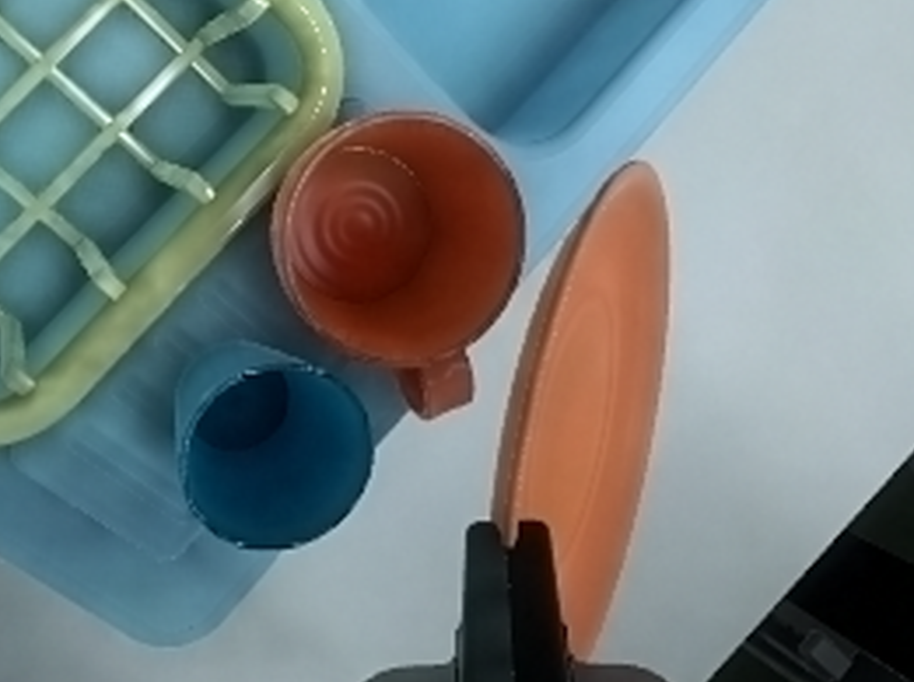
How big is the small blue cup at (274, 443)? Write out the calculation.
True span: about 4.3 cm
Edges: (274, 350), (274, 552)
Span in the image = 552 - 350 = 202 px
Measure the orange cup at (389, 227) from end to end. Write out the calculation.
True span: about 5.9 cm
Edges: (301, 156), (500, 317)
Span in the image = sqrt((500 - 301)^2 + (317 - 156)^2) = 256 px
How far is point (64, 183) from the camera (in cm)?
28.2
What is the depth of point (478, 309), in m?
0.24
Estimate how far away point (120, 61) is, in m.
0.29
